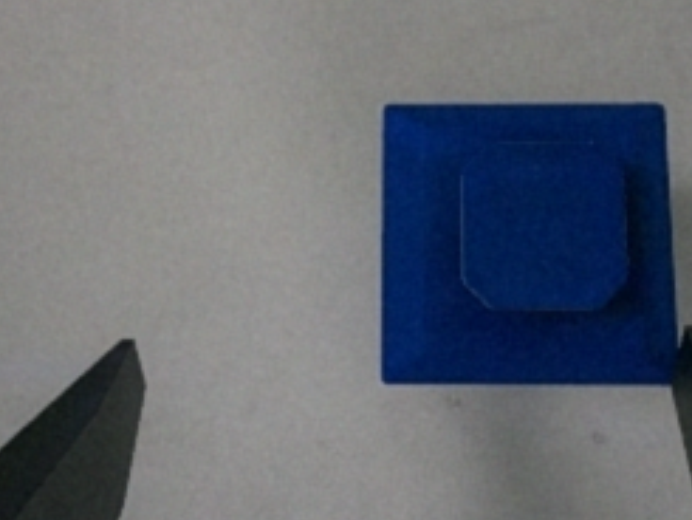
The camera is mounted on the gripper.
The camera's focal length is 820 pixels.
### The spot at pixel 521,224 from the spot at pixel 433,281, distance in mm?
19 mm

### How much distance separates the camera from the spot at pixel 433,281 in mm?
122 mm

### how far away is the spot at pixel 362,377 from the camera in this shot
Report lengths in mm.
197 mm

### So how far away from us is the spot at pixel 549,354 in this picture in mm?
121 mm

